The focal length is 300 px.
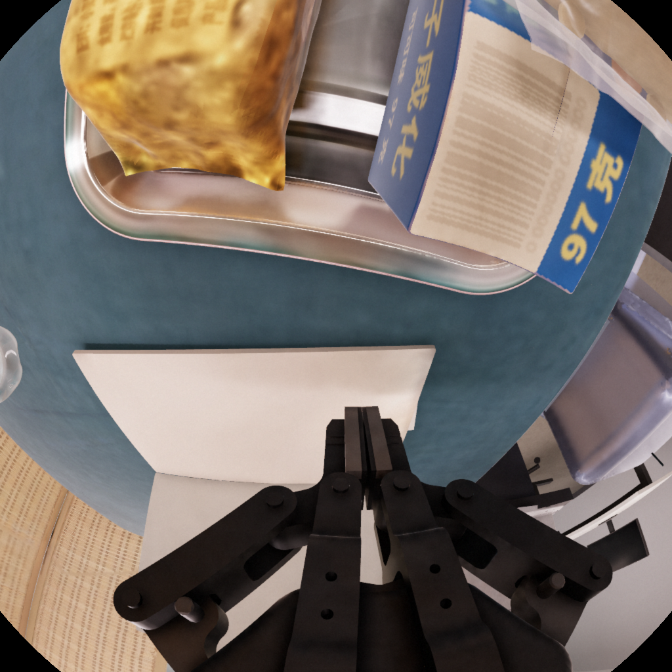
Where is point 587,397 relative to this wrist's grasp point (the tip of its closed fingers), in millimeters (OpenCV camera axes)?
(308, 38, 162)

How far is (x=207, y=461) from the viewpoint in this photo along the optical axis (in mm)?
201

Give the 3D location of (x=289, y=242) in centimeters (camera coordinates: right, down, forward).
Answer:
(-1.4, -2.9, 8.9)

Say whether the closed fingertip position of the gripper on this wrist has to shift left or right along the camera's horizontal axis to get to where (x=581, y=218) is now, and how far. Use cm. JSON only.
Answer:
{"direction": "right", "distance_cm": 4.2}

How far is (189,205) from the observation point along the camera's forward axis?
82 millimetres

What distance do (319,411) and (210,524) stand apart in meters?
0.144

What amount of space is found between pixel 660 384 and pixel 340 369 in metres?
0.331

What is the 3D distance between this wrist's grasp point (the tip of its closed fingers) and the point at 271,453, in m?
0.101

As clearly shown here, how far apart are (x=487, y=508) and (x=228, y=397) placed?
132 mm

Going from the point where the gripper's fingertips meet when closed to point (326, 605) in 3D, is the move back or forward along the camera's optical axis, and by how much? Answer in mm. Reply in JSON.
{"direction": "back", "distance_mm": 75}

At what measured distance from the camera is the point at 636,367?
0.676 ft

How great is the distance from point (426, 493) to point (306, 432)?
10.5cm

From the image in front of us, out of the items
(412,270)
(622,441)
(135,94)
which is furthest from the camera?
(622,441)

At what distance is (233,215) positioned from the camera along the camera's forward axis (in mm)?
83

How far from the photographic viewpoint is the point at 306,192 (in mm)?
90

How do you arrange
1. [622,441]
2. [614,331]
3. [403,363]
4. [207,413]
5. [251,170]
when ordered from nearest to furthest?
[251,170] → [403,363] → [207,413] → [622,441] → [614,331]

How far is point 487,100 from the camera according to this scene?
0.110 ft

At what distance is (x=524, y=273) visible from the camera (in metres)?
0.095

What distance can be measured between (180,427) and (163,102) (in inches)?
7.16

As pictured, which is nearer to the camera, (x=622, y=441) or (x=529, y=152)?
(x=529, y=152)

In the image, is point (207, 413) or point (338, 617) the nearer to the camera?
point (338, 617)

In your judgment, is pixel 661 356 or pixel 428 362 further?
pixel 661 356

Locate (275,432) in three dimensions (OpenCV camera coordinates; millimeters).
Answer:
(-37, 59, 174)

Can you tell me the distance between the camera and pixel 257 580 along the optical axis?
64mm

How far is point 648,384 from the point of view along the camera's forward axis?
187 mm

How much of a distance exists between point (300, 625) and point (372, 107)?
0.132m

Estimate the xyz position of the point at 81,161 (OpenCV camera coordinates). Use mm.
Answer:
(-87, -60, 63)
